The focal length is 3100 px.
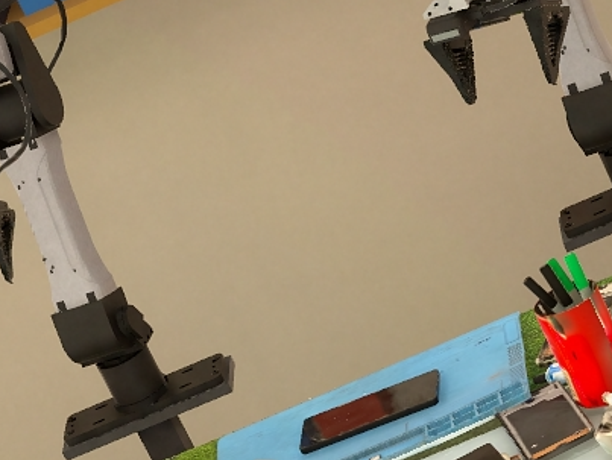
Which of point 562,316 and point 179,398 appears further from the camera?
point 179,398

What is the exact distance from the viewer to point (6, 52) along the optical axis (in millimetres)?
3431

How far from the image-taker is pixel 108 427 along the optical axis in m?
3.533

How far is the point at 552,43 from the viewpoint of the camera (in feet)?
10.233

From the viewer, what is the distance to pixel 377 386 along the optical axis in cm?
335.0

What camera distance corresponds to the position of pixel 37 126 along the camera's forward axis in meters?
3.444

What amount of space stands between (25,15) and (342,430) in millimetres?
1080

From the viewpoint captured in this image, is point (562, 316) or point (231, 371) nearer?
point (562, 316)

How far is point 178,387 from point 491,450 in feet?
2.013

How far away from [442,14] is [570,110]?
1.179 feet

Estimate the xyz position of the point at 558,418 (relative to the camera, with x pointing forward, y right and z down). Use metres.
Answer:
(3.057, 0.249, 0.186)

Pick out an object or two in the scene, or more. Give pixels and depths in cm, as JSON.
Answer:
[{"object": "blue repair mat", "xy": [466, 365], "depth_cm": 329.6}, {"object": "black phone", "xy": [334, 418], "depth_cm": 330.0}]

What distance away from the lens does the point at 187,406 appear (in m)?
3.517

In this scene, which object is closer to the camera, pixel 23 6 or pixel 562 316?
pixel 562 316

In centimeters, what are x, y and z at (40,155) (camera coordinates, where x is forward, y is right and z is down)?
(344.9, -29.5, -8.3)

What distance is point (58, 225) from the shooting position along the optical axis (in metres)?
3.463

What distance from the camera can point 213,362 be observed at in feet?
11.687

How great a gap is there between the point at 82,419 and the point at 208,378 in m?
0.166
